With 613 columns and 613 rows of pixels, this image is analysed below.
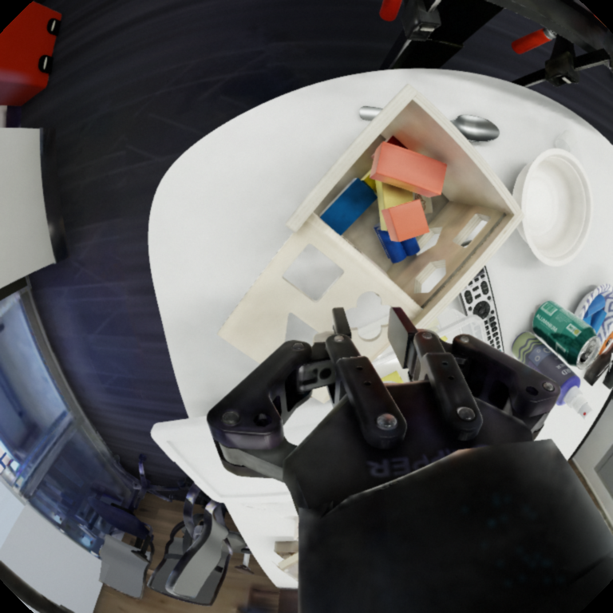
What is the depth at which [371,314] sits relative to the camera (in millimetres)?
372

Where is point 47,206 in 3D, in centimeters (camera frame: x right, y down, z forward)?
(-126.6, -49.0, 90.7)

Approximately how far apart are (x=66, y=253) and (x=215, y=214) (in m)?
1.38

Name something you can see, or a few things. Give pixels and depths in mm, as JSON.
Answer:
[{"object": "blue block", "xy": [349, 209], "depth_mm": 276}, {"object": "green soda can", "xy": [550, 318], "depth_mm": 319}, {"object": "white bowl", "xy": [548, 219], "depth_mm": 293}, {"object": "chair", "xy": [205, 547], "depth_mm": 857}]

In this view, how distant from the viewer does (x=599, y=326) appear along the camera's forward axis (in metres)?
0.33

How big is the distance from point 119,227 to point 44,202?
477 millimetres

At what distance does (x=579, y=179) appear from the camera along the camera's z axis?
22.5cm

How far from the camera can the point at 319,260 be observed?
0.34 metres

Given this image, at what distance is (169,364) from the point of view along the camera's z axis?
135.5cm

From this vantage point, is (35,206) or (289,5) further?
(35,206)

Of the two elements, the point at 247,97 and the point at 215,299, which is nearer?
the point at 215,299

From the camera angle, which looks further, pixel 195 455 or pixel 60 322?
pixel 60 322

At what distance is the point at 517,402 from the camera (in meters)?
0.08

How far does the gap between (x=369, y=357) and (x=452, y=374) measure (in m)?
0.16

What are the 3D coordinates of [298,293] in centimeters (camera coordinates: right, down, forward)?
(-0.6, -1.0, 22.3)

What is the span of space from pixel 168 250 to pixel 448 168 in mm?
342

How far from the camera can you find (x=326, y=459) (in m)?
0.07

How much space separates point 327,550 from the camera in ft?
0.12
